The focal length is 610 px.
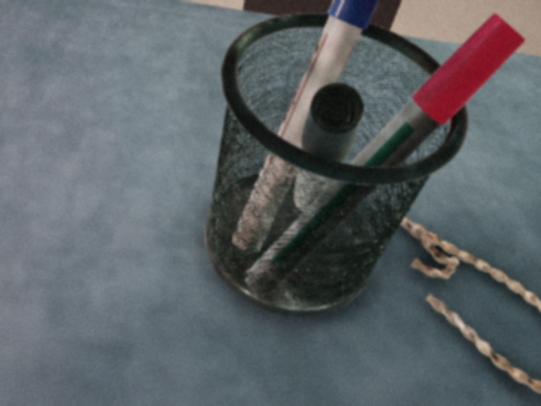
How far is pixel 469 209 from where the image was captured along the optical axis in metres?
0.33

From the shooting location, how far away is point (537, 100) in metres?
0.40

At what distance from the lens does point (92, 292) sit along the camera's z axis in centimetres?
25.1

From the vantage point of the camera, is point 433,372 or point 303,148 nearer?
point 303,148

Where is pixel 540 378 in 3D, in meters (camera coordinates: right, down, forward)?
(0.116, 0.075, 0.268)

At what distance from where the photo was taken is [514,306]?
0.953ft

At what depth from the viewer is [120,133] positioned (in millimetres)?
313

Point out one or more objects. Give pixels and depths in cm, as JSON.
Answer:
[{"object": "pen cup", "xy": [355, 247], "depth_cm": 22.7}, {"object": "red marker", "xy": [383, 154], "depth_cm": 22.2}, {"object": "rope", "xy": [434, 240], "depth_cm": 30.3}]

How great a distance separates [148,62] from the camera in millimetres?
354

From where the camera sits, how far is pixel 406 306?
0.913 ft

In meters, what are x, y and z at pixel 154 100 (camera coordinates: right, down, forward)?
(-0.065, -0.057, 0.334)

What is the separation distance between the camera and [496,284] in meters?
0.30

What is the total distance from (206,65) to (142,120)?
63mm

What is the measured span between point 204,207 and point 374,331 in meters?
0.10

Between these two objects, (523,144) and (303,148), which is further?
(523,144)

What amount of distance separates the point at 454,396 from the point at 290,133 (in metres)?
0.13

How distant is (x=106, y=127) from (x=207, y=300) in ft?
0.38

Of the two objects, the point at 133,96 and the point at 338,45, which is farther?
the point at 133,96
